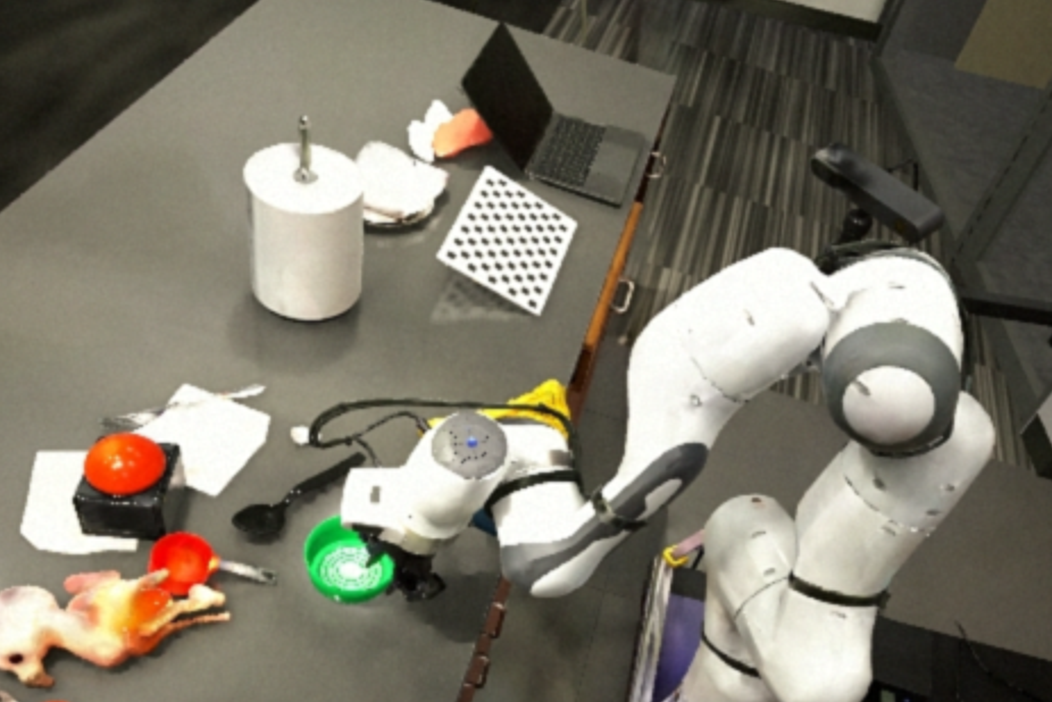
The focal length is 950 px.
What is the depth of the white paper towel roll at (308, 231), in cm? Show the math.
Physical size ≈ 16.6 cm
Edge pixels: (248, 231), (362, 231)
Size in the image = 362 - 248 = 114 px
Distance = focal length * physical size / size in the image = 950 * 16.6 / 114 = 138.3 cm
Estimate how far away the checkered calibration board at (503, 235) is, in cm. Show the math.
Physical size ≈ 20.0 cm
Edge pixels: (461, 211), (558, 267)
Size in the image = sqrt((558 - 461)^2 + (267 - 211)^2) = 112 px
Distance = focal length * physical size / size in the image = 950 * 20.0 / 112 = 169.6 cm
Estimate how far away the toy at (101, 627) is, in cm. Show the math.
Physical size ≈ 11.1 cm
Edge pixels: (88, 575), (112, 667)
Size in the image = sqrt((112 - 88)^2 + (667 - 575)^2) = 95 px
Distance = focal length * physical size / size in the image = 950 * 11.1 / 95 = 111.0 cm
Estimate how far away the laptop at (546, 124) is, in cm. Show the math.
Physical size ≈ 39.1 cm
Edge pixels: (470, 63), (627, 188)
Size in the image = sqrt((627 - 470)^2 + (188 - 63)^2) = 201 px
Distance = focal length * physical size / size in the image = 950 * 39.1 / 201 = 184.8 cm
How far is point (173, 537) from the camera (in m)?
1.17
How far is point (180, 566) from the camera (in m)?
1.18
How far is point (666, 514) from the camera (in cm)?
263.0
